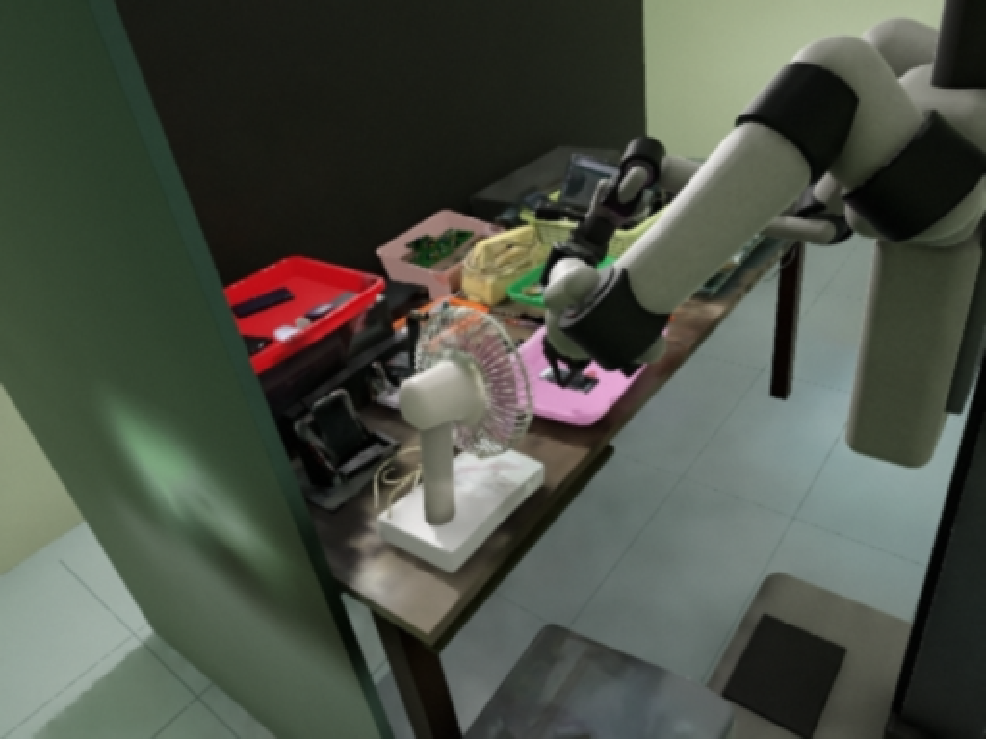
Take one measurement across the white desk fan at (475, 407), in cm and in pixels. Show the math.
Actual span ~ 33.0 cm
Opposite edges: (448, 571), (491, 315)
Apparent span = sqrt((491 - 448)**2 + (571 - 315)**2) = 260 px
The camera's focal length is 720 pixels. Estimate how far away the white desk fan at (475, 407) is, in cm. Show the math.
Depth = focal length * actual span / apparent span = 720 * 33.0 / 260 = 91.4 cm
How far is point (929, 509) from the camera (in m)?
1.78
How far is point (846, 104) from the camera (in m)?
0.57
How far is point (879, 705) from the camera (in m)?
1.19
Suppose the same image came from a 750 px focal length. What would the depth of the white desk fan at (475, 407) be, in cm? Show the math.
Depth = focal length * actual span / apparent span = 750 * 33.0 / 260 = 95.2 cm
